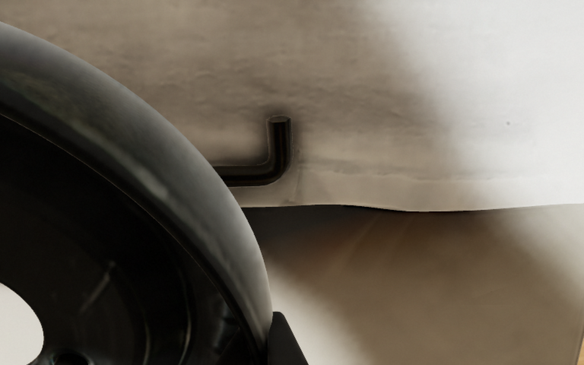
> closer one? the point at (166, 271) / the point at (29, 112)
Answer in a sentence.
The point at (29, 112) is nearer.
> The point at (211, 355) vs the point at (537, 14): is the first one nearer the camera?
yes
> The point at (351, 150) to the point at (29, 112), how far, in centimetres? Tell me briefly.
Around 13.2 cm.
